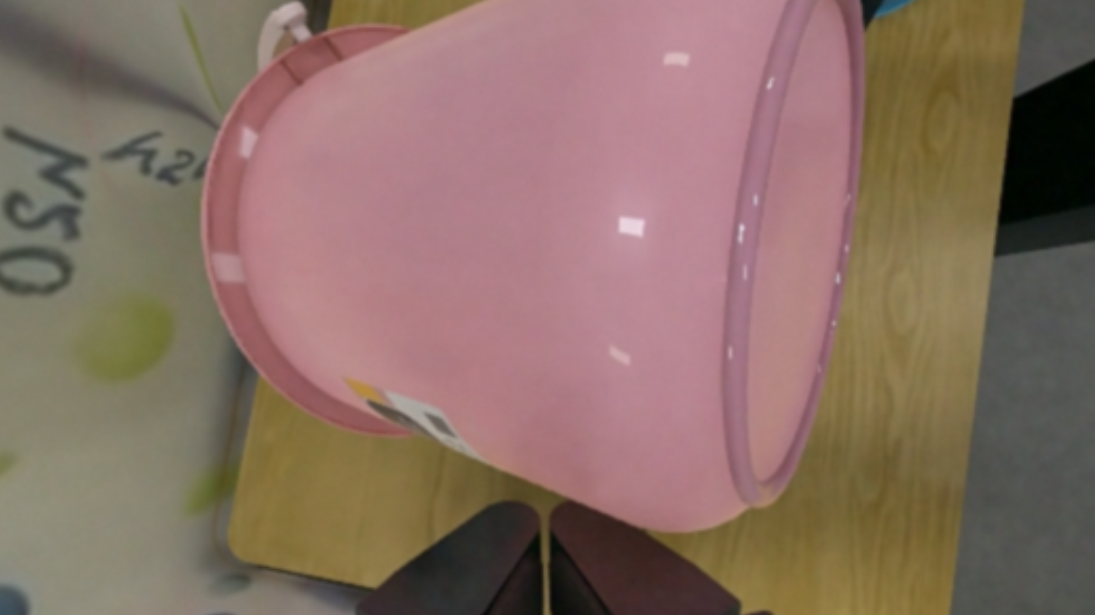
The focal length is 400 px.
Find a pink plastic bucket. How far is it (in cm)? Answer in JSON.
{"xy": [516, 214], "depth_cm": 6.8}
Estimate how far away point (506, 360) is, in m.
0.077
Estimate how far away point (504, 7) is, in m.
0.089
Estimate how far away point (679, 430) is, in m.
0.069
